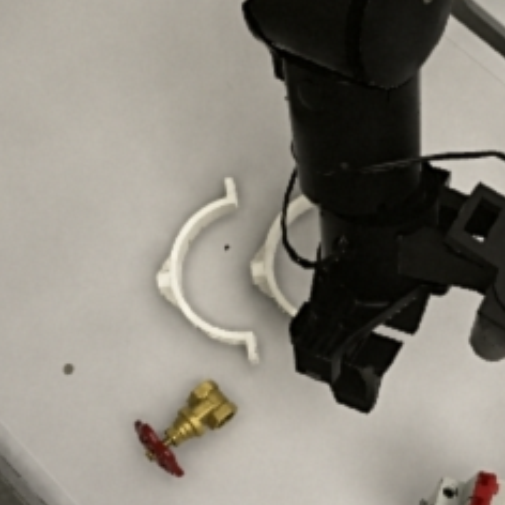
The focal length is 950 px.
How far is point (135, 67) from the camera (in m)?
0.800
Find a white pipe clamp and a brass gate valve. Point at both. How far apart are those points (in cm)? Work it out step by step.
White pipe clamp: pixel (191, 227), depth ≈ 74.2 cm
Brass gate valve: pixel (215, 401), depth ≈ 70.4 cm
Difference in the image plane ≈ 13.4 cm
Depth difference = 74.2 − 70.4 = 3.8 cm
Straight-line distance = √(difference in the image plane² + depth difference²) = √(13.4² + 3.8²) = 13.9 cm
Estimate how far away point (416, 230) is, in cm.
43.2
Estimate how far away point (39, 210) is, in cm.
77.9
